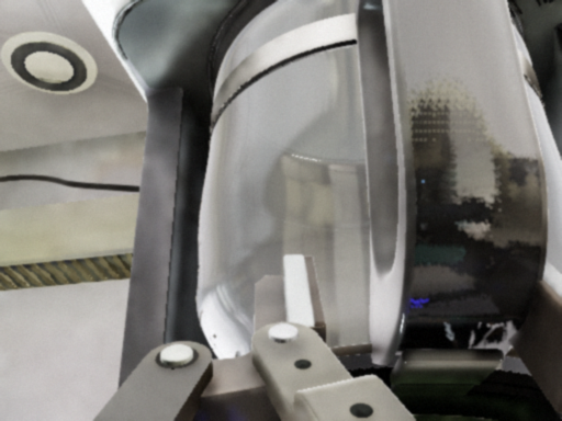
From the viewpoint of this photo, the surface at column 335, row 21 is 0.24 m away.
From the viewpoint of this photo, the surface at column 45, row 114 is 0.62 m away.
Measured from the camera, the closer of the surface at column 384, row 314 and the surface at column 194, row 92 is the surface at column 384, row 314.
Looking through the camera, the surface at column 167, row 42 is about 0.29 m away.
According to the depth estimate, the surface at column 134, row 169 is 0.67 m from the camera.
